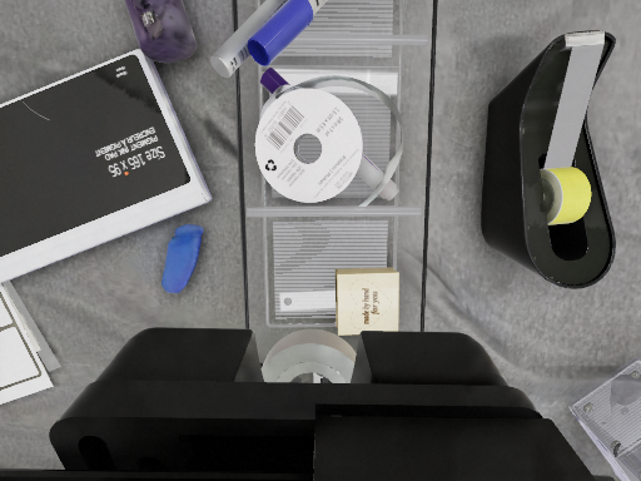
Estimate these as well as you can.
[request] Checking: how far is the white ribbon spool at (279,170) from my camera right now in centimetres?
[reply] 22.9 centimetres
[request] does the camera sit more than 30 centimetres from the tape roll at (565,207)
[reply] no
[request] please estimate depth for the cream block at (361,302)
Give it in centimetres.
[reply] 24.0 centimetres
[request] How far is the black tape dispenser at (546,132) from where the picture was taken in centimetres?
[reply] 21.1 centimetres
